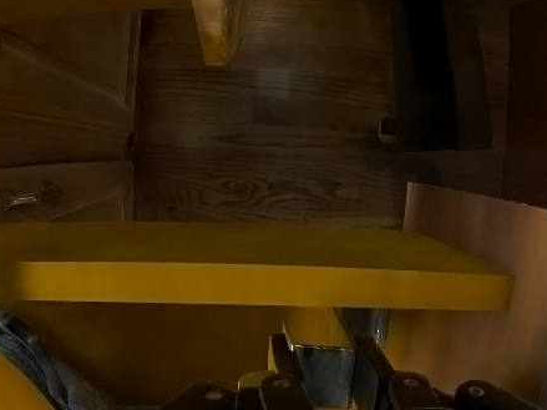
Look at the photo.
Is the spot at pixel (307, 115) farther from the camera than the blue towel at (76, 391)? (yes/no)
yes
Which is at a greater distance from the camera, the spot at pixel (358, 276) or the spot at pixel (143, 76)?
the spot at pixel (143, 76)
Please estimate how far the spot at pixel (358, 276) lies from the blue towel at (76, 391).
0.122 m
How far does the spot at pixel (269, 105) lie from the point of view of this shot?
0.952 m
